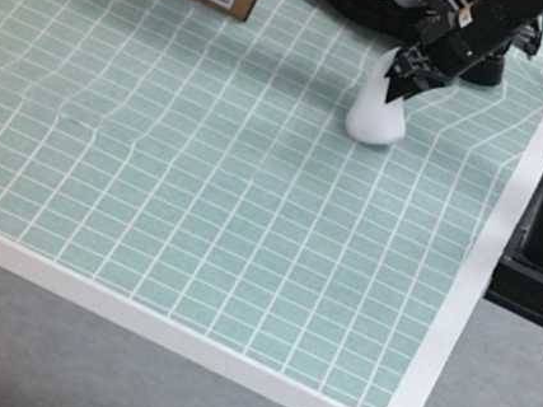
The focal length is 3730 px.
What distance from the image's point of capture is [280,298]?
371.1 centimetres

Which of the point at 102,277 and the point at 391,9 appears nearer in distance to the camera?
the point at 102,277

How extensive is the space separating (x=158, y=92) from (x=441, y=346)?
49.2cm

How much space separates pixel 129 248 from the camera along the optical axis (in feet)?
12.043

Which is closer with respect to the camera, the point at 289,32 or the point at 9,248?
the point at 9,248

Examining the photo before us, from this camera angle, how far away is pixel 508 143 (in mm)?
4355

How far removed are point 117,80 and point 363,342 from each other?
508mm

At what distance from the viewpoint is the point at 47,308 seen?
5257mm

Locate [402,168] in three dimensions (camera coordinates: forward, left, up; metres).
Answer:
(4.149, -0.146, 0.039)

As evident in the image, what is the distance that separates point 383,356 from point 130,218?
29.1 centimetres

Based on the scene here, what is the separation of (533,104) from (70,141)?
33.29 inches

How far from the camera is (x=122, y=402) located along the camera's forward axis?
5.094 meters

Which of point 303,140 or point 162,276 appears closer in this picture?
point 162,276

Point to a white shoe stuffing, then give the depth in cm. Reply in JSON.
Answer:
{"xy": [359, 126], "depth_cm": 415.9}

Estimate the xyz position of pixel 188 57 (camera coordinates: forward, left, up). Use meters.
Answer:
(4.185, 0.092, 0.163)

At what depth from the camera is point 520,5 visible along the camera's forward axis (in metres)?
4.033

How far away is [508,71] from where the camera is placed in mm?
4573

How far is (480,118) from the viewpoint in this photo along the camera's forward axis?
4.389 m
